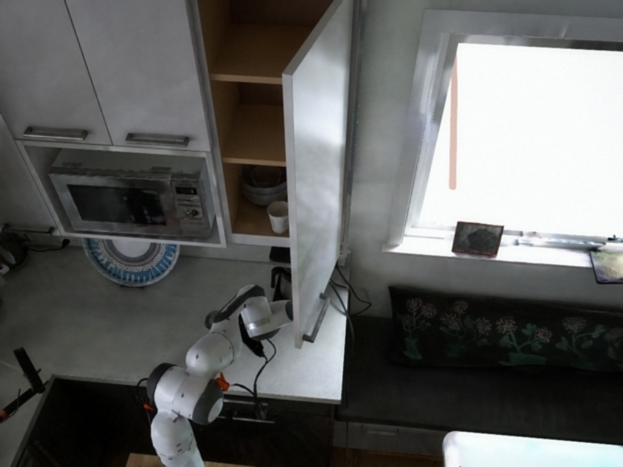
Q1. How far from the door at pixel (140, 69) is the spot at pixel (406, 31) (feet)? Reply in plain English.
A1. About 2.6 feet, straight-line.

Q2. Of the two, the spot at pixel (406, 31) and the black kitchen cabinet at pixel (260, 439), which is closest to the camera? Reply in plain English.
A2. Pretty sure it's the spot at pixel (406, 31).

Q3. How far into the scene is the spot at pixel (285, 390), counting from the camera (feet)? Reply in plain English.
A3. That's 6.8 feet.

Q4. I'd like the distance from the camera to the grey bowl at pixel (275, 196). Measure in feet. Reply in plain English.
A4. About 6.3 feet.

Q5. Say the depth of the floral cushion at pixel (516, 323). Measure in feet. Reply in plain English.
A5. Depth: 8.0 feet.

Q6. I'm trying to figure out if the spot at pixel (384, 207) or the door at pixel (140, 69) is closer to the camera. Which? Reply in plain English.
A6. The door at pixel (140, 69) sits closer.

